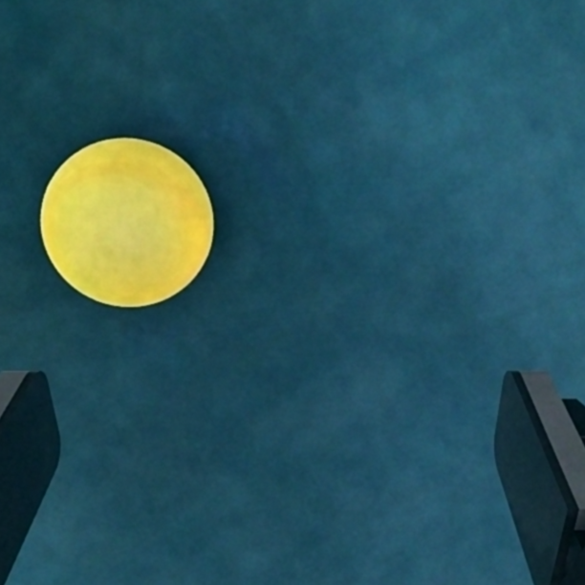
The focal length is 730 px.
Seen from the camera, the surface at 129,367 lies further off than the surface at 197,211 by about 2.0 inches.
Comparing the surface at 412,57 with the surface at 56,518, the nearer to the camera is the surface at 412,57.
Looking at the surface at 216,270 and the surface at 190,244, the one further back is the surface at 216,270.
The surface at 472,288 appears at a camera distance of 10.0 inches.
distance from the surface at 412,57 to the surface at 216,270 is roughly 3.8 inches
